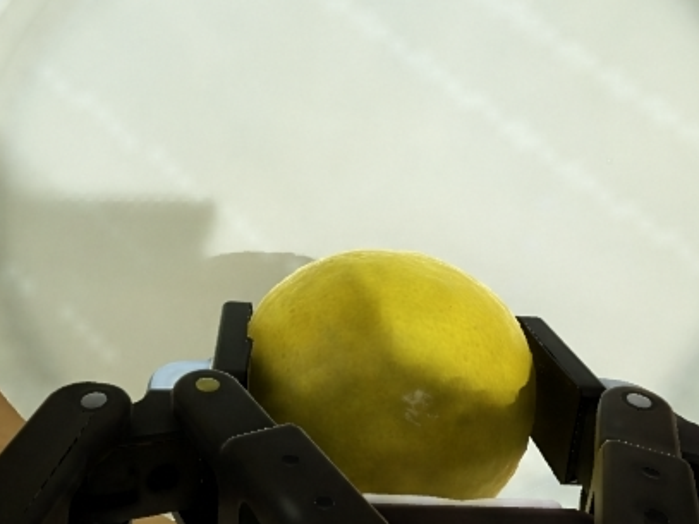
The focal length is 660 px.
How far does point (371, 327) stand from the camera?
0.412ft

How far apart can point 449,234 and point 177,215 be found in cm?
8.5

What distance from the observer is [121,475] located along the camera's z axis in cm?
10.8

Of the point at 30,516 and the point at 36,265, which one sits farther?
the point at 36,265

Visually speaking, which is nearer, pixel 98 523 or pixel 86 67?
pixel 98 523

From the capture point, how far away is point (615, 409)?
121mm

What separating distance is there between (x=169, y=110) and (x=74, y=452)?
4.37 inches

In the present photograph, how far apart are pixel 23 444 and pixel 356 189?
124 millimetres

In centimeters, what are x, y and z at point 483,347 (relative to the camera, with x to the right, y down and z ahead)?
(2.5, 1.6, 13.2)

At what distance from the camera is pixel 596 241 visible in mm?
212

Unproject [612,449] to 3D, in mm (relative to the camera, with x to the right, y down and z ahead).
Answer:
(38, 27, 101)

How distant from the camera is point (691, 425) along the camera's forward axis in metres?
0.131

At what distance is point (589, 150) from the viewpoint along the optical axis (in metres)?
0.194

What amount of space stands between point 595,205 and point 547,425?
3.33 inches

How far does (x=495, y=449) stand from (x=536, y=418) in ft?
0.080

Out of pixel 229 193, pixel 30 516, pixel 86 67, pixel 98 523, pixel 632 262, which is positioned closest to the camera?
pixel 30 516

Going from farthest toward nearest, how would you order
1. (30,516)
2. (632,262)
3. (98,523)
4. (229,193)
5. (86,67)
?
1. (632,262)
2. (229,193)
3. (86,67)
4. (98,523)
5. (30,516)

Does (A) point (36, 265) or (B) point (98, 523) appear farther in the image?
(A) point (36, 265)

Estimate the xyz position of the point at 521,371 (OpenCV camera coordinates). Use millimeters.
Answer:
(35, 22, 140)

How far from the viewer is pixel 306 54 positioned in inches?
6.82

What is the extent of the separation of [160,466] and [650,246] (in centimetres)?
16.7

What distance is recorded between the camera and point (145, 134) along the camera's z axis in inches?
7.25

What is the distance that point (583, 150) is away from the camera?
19.4 centimetres
